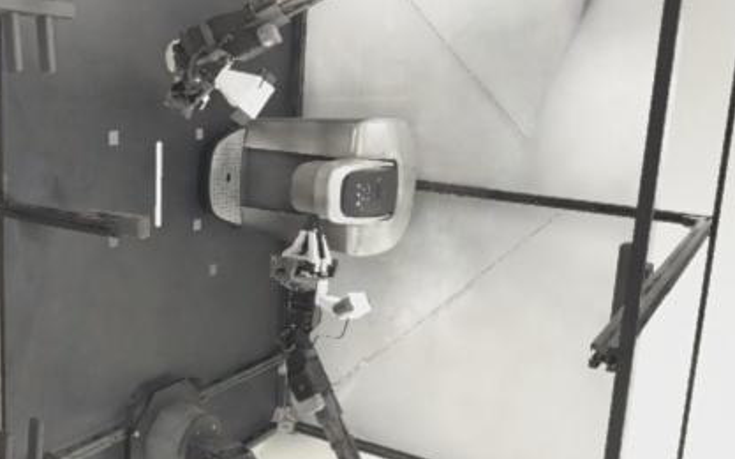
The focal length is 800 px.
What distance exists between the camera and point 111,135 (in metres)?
1.261

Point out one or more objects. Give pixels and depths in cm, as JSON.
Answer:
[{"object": "perforated tray", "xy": [230, 203], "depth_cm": 151.4}]

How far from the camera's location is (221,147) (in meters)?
1.467

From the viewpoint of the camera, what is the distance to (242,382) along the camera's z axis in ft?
5.567

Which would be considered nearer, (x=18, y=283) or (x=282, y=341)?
(x=18, y=283)

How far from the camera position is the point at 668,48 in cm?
56.8

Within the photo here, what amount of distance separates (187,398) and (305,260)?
15.55 inches

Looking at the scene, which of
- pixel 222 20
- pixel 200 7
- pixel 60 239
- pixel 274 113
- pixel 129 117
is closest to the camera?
pixel 222 20

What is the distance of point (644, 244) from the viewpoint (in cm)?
59.2

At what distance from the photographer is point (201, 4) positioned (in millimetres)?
1413

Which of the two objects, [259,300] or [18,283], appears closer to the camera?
[18,283]

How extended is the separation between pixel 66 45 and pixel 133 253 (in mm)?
366

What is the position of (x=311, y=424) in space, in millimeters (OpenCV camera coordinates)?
(-129, 445, 1812)

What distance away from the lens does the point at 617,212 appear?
56.32 inches

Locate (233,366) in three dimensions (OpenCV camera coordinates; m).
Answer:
(-0.281, 0.287, 1.659)

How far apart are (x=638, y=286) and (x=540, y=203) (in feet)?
2.972

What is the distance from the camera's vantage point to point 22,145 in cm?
110.9

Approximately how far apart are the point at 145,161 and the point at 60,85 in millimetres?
219
